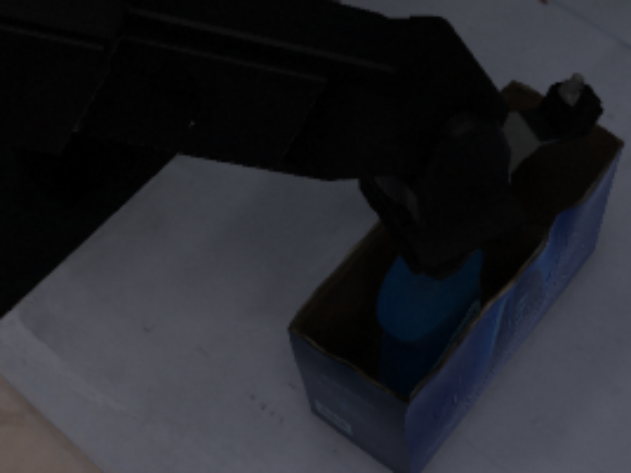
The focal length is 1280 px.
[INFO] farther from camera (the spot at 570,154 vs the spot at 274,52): spot at 570,154
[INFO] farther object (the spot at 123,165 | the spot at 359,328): spot at 123,165
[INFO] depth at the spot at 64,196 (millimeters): 1532
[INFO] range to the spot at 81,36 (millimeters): 499
